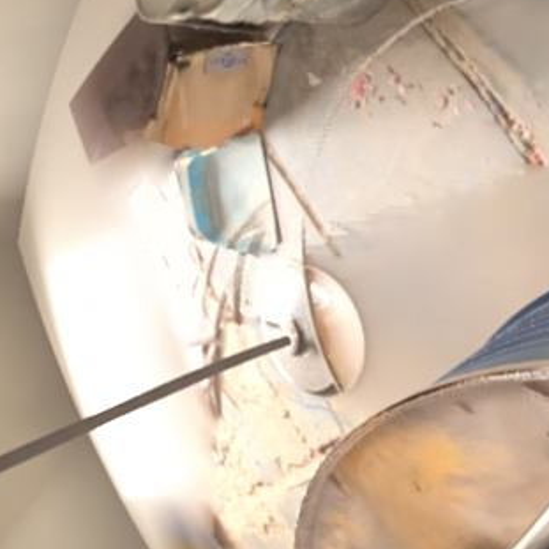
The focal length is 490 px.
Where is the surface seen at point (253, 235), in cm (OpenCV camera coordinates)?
(-7.8, -14.1, 177.9)

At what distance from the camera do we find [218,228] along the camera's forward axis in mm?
1921

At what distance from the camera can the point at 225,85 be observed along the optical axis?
1757mm

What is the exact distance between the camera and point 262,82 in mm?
1614

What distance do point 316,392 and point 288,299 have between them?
1.121 ft

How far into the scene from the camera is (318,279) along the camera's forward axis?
1.563m

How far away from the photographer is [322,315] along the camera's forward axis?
5.109 feet

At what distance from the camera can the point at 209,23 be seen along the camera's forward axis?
4.711 feet

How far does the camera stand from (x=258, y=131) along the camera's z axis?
5.488ft

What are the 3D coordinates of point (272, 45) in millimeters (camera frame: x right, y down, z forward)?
(-37, -777, 1550)

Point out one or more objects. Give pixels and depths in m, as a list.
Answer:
- cardboard box (223, 87): 1.766 m

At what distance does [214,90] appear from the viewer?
1.809m
